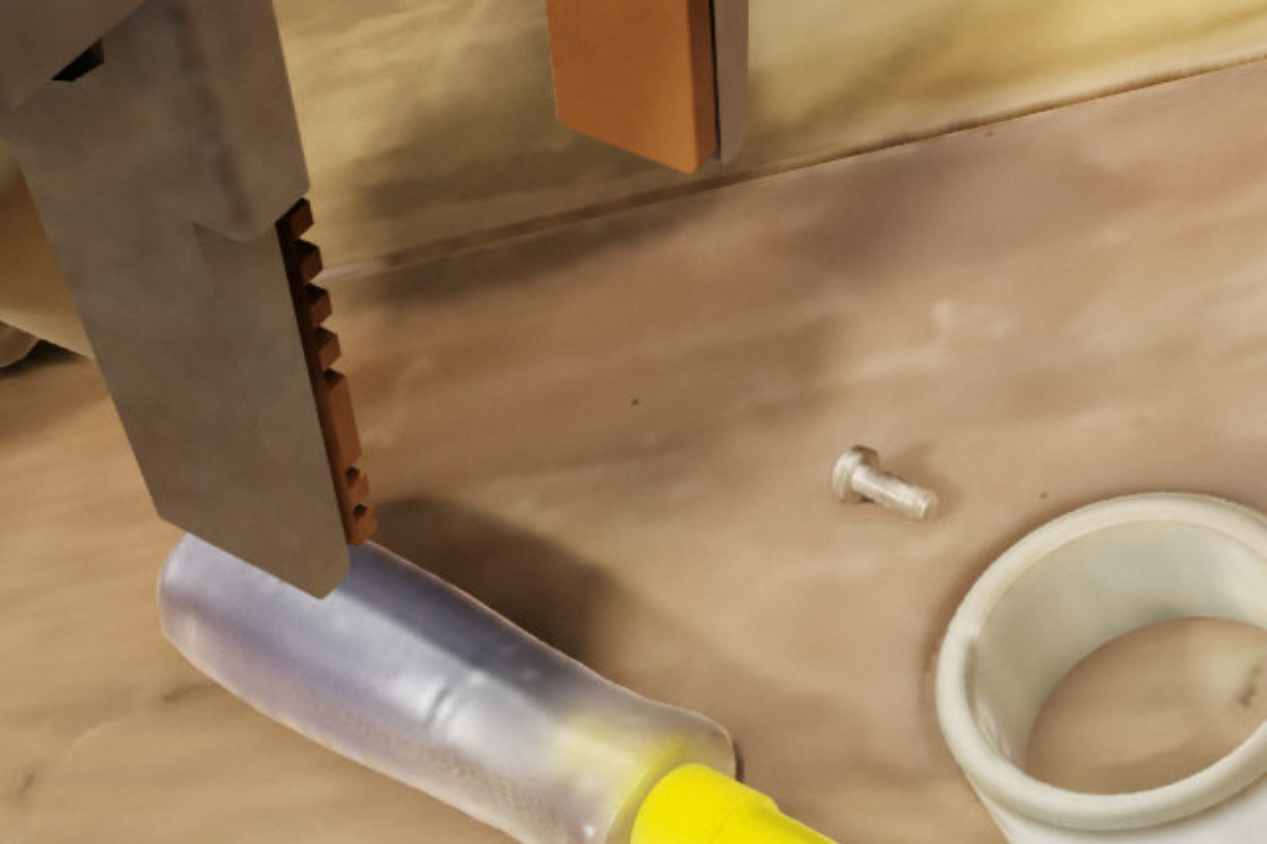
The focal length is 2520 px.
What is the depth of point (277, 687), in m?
0.300
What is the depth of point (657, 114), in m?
0.206
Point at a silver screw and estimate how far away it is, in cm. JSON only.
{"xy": [865, 468], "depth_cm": 29.3}
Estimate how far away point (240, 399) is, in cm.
16.6
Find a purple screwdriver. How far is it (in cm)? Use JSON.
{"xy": [323, 670], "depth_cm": 29.5}
